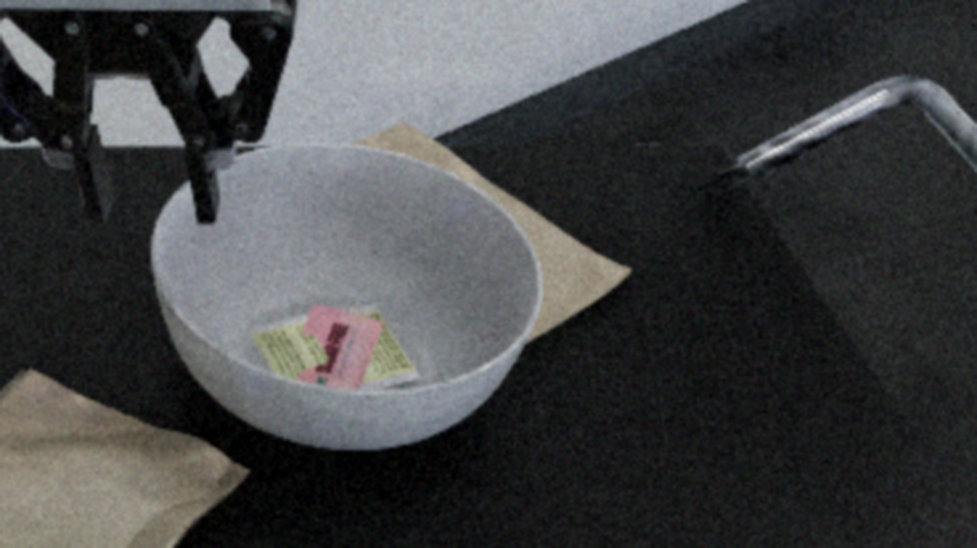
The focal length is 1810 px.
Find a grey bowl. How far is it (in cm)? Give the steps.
Location: (268, 210)
Edge pixels: (158, 296), (542, 296)
Apparent span = 542 - 158 = 384 px
True span ≈ 16.9 cm
Depth = focal length * true span / apparent span = 1810 * 16.9 / 384 = 79.7 cm
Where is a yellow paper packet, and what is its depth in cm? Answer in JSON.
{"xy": [300, 353], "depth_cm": 82.9}
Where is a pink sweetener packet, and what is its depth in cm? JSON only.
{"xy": [348, 361], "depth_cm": 83.0}
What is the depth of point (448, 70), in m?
2.40
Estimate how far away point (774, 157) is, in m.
0.99
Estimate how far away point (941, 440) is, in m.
2.41
